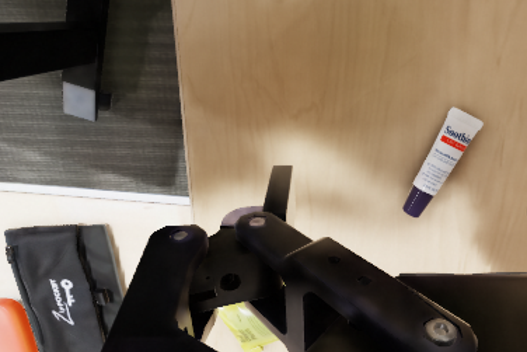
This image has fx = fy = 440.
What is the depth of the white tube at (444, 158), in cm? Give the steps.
Physical size ≈ 6.3 cm
Edges: (428, 193), (467, 113)
Size in pixels = √((467 − 428)² + (193 − 113)²) = 89 px
Distance = focal length × physical size / size in pixels = 440 × 6.3 / 89 = 31.1 cm
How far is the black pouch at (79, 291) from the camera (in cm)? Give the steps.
Physical size ≈ 10.2 cm
Edges: (24, 304), (120, 282)
Size in pixels = √((120 − 24)² + (304 − 282)²) = 98 px
Distance = focal length × physical size / size in pixels = 440 × 10.2 / 98 = 45.8 cm
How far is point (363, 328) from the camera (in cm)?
8.1
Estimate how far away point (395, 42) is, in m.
0.30
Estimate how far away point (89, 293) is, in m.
0.46
